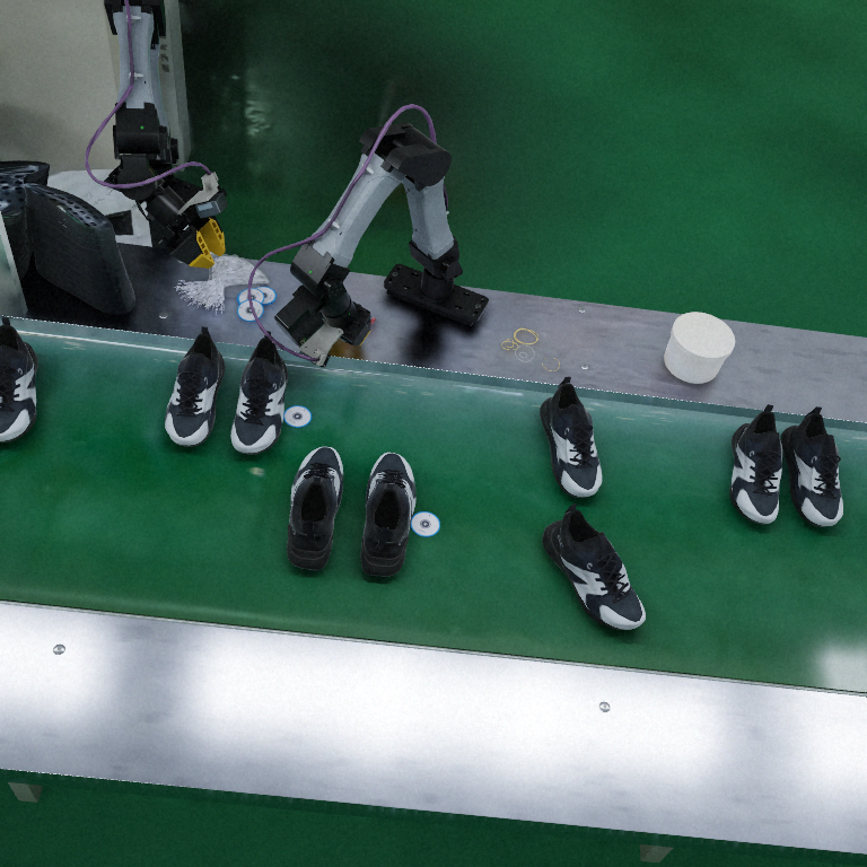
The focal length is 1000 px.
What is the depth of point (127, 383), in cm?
177.7
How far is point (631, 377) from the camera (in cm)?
189.5
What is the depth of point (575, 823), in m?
1.359
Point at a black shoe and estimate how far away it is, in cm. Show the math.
Location: (601, 600)
Edge pixels: (560, 520), (631, 628)
Size in the image = √((631 - 560)² + (628 - 520)²) = 129 px
Real size ≈ 20.0 cm
Depth = focal length × real size / size in the image = 1000 × 20.0 / 129 = 155.0 cm
